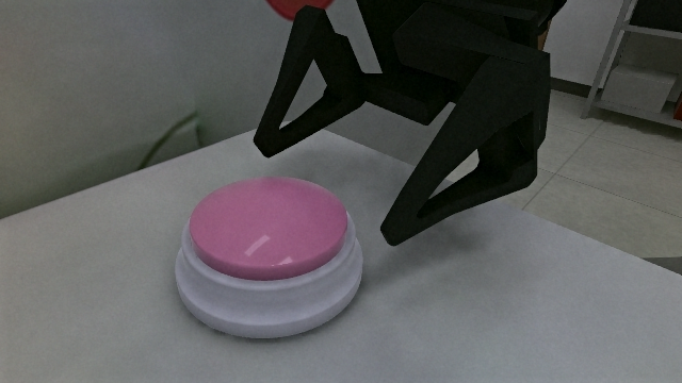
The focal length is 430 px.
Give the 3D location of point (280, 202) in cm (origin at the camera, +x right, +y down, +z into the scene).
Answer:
(-2.6, 0.5, 18.6)

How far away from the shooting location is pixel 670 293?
0.694 ft

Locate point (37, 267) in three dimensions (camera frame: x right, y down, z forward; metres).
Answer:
(-0.143, 0.036, 0.202)

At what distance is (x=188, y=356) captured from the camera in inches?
6.52

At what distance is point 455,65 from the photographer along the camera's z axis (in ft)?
0.597

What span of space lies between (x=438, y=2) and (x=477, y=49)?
0.132 feet

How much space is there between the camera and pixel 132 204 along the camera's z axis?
0.820ft

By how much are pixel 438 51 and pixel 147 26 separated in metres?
0.199

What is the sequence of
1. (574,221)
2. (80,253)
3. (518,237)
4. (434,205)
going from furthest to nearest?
(574,221)
(518,237)
(80,253)
(434,205)

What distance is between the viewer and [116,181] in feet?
0.888

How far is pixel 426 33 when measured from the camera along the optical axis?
0.610 ft

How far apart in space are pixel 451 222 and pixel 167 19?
22.8cm

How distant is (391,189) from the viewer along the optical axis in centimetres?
28.1

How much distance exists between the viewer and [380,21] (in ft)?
0.768

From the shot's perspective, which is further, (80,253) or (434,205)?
(80,253)

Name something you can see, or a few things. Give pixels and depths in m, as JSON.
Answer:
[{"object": "pink button", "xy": [285, 228], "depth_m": 0.175}]

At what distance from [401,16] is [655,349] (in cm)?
19.1

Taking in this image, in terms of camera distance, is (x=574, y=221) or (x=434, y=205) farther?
(x=574, y=221)
